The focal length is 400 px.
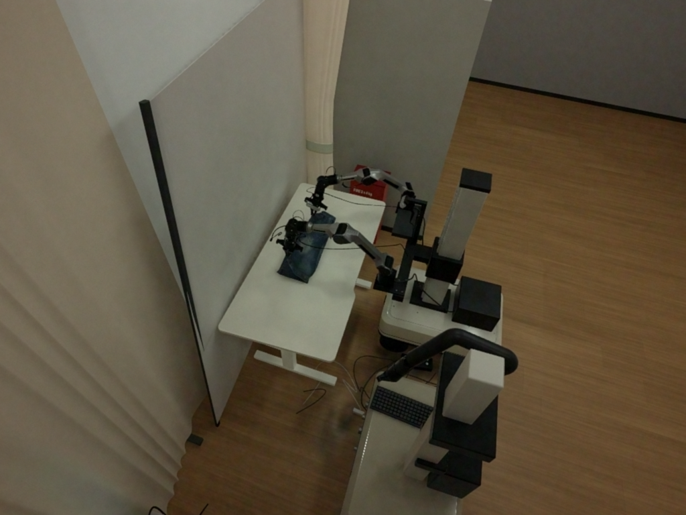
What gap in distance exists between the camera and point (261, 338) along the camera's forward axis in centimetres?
196.3

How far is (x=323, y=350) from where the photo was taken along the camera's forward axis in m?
1.938

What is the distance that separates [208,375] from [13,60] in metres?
1.550

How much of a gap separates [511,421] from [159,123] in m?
2.511

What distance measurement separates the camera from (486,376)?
3.568 ft

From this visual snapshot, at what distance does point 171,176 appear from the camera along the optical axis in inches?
53.28

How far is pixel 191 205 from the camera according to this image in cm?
152.5

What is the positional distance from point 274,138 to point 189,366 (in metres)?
1.348

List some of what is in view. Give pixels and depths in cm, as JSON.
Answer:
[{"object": "keyboard", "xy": [395, 406], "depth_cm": 209.1}]

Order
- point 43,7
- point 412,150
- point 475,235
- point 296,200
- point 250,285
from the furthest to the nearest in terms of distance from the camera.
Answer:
point 475,235 → point 412,150 → point 296,200 → point 250,285 → point 43,7

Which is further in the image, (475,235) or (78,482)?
(475,235)

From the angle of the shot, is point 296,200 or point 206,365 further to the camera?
point 296,200

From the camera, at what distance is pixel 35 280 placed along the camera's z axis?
1.038m

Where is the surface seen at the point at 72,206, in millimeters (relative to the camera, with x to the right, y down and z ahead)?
(-797, -151, 1174)

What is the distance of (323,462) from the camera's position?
228.5 cm

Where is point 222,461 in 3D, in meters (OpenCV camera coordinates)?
(-0.683, 1.155, 2.262)

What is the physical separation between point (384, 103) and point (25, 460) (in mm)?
2544

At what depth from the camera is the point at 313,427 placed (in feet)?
7.899
